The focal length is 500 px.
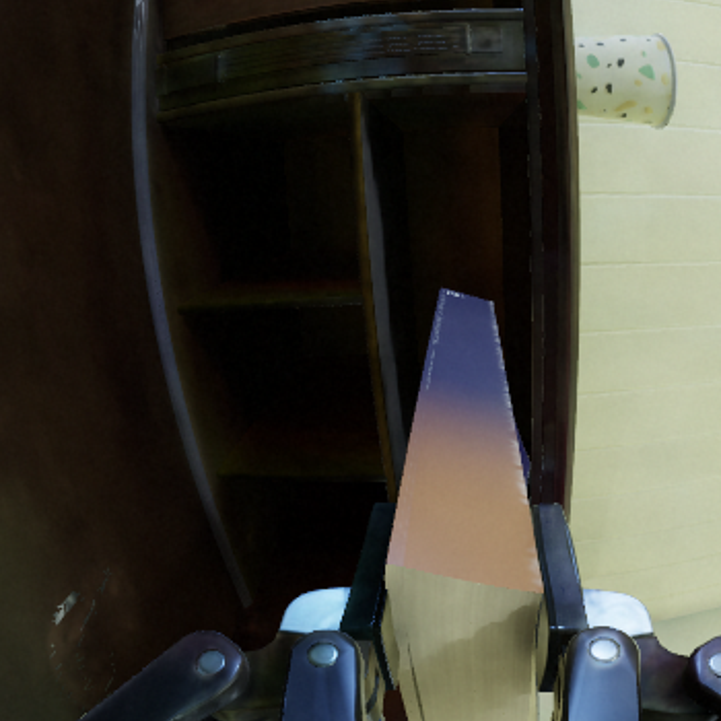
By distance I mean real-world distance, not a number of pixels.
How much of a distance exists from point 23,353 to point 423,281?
0.407 meters

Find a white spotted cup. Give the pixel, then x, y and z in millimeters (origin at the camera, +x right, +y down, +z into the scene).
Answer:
[633,81], at (196, -211, 289)

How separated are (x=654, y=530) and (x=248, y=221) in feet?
2.290

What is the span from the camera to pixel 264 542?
1.380 feet

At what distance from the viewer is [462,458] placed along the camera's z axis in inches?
4.52

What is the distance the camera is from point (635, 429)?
1.913 ft

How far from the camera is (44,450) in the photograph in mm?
196

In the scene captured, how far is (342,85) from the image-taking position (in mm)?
244

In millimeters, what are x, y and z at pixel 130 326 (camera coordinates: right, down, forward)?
(-134, -17, 269)

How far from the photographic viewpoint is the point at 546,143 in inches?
9.13

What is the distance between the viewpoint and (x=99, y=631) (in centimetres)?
20.8

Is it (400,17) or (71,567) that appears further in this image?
(400,17)

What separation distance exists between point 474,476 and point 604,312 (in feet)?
1.670

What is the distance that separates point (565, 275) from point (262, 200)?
0.305 metres

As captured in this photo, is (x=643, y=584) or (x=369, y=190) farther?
(x=643, y=584)

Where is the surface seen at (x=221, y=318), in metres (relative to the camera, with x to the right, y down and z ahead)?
(-0.108, -0.030, 0.374)

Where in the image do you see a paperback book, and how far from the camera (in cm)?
(478,664), 8.9 cm

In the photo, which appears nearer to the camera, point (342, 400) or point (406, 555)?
point (406, 555)

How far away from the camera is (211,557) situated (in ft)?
1.102
